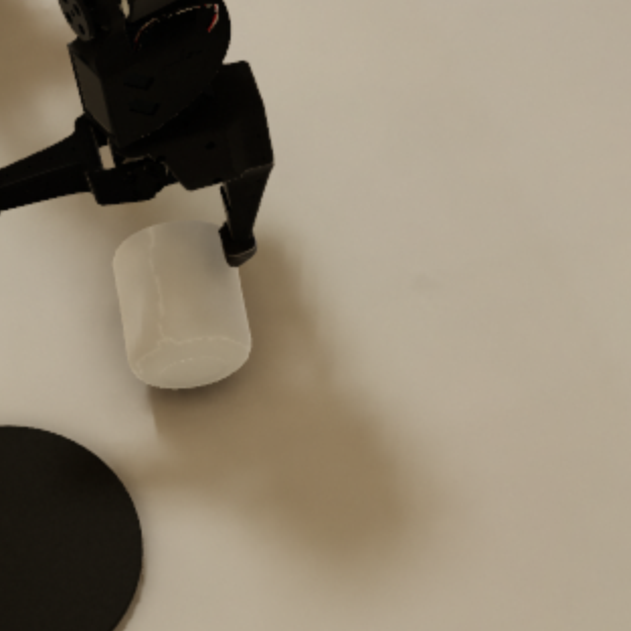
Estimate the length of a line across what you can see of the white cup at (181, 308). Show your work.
Actual span ≈ 7.7 cm
Edges: (165, 222), (196, 386)
Apparent span = √((196 − 165)² + (386 − 222)²) = 167 px
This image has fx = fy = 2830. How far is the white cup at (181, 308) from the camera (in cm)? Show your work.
Distance = focal length × actual span / apparent span = 2830 × 7.7 / 167 = 130.5 cm
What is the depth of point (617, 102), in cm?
136.5
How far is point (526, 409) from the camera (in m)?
1.283
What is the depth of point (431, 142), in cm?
134.9
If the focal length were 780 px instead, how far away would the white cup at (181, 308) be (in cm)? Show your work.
Distance = focal length × actual span / apparent span = 780 × 7.7 / 167 = 36.0 cm
